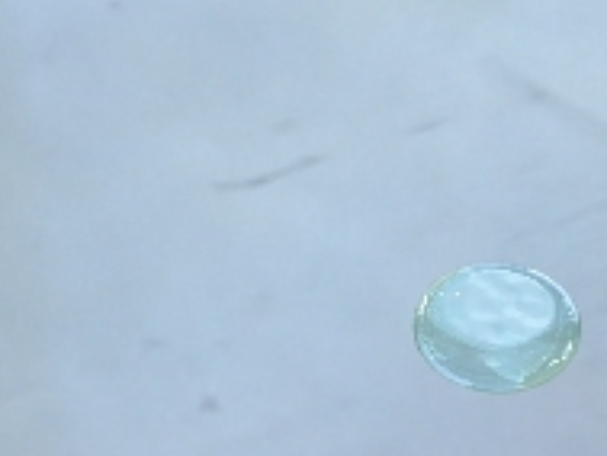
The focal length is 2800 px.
| farther of the spot at [139, 447] and the spot at [155, 91] | the spot at [155, 91] |
| the glass bead at [470, 313] camera distance | 12.0 inches |
| depth of the spot at [239, 94] | 13.7 inches |
| camera range to the spot at [528, 75] | 13.9 inches |
| the spot at [464, 396] z-depth | 12.1 inches |
